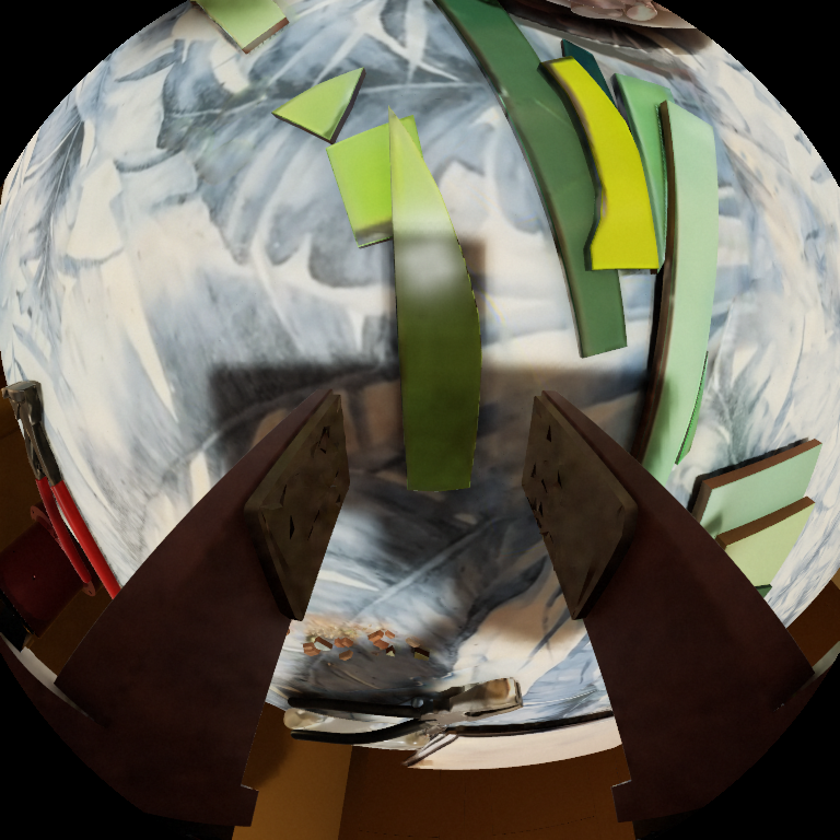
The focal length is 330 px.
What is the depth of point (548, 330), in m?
0.090
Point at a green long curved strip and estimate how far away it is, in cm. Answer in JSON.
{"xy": [433, 436], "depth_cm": 9.7}
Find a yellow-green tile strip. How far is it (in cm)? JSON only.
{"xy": [613, 146], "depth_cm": 6.0}
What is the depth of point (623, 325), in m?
0.085
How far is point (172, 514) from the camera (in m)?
0.123
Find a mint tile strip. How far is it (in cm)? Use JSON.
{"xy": [660, 408], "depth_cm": 8.9}
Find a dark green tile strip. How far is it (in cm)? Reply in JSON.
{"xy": [523, 97], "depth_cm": 6.1}
